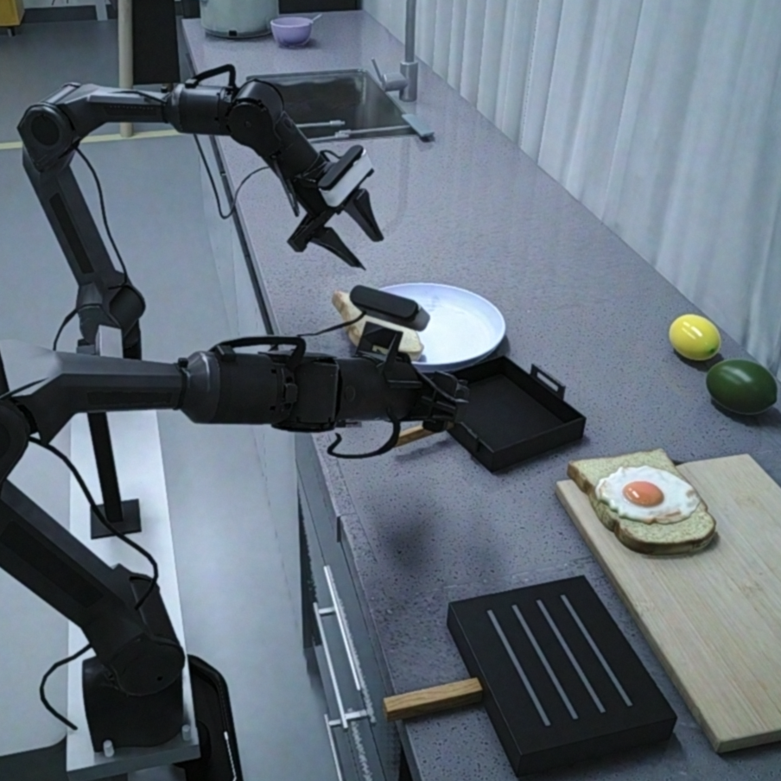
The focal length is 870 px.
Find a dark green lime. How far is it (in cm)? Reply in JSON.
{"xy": [726, 377], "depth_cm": 105.9}
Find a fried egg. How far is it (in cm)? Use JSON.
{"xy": [631, 499], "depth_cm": 88.7}
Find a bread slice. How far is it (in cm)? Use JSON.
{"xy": [644, 536], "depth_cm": 85.9}
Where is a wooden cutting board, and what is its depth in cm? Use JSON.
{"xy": [779, 658], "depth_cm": 75.9}
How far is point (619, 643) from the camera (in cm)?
75.6
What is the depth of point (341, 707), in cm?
107.6
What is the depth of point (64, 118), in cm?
104.2
